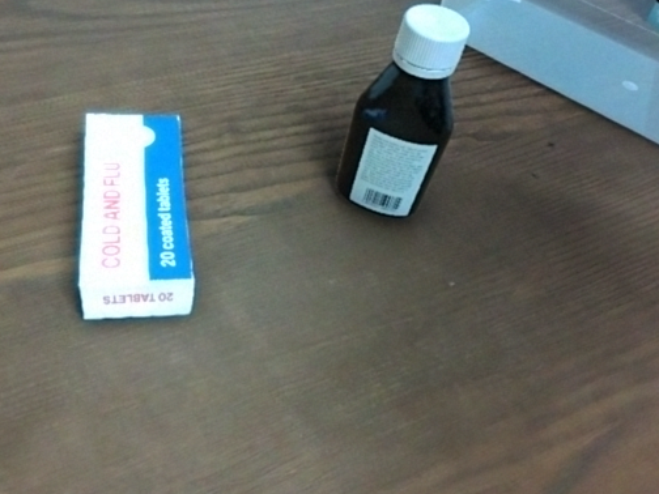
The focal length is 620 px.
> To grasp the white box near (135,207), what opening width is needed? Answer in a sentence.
The width of the white box near (135,207) is 1.9 inches.
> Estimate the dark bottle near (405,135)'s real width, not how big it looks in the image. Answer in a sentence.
Width-wise, the dark bottle near (405,135) comes in at 2.0 inches.
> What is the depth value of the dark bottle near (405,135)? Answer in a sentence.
The estimated depth of the dark bottle near (405,135) from the camera is 12.0 inches.
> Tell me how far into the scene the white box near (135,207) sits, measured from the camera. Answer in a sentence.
The white box near (135,207) has a depth from the camera of 11.8 inches.
